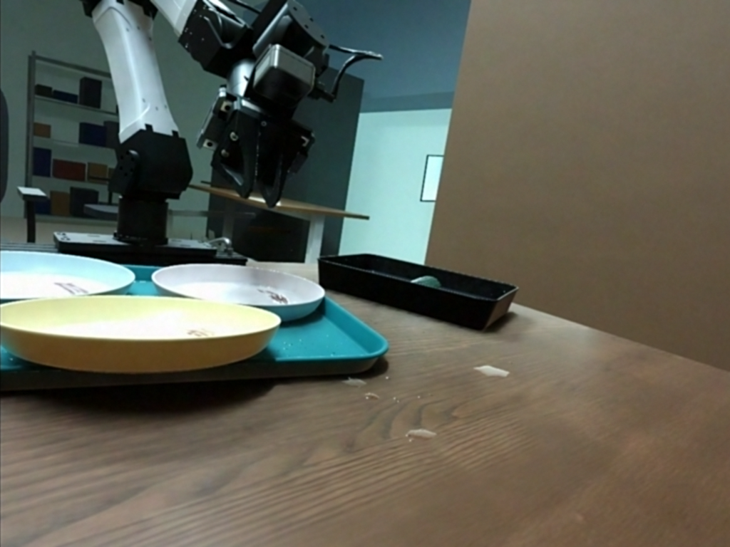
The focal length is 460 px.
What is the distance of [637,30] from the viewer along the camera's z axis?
64.9cm

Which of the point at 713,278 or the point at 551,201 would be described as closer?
the point at 713,278

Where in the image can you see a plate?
(127, 335)

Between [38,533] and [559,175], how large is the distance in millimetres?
755

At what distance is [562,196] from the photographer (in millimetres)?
731

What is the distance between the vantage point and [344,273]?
0.639 meters

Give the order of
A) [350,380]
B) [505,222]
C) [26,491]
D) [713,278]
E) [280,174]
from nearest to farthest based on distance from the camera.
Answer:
[26,491]
[350,380]
[280,174]
[713,278]
[505,222]

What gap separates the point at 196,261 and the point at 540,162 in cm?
57.2

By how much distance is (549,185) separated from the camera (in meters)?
0.747

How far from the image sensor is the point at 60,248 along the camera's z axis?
1.839 feet

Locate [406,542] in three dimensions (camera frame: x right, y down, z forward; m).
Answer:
(0.018, 0.116, 0.198)

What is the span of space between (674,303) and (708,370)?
9.6 centimetres

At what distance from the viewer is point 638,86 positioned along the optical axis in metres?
0.647

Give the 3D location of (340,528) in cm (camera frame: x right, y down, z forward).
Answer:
(-1.1, 11.1, 20.0)

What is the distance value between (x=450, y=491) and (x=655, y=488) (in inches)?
5.23

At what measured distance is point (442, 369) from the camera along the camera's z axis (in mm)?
416

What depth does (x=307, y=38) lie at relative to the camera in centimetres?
45.4

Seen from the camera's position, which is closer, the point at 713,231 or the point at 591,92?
the point at 713,231

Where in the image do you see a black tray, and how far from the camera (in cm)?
(450, 301), 57.0 cm
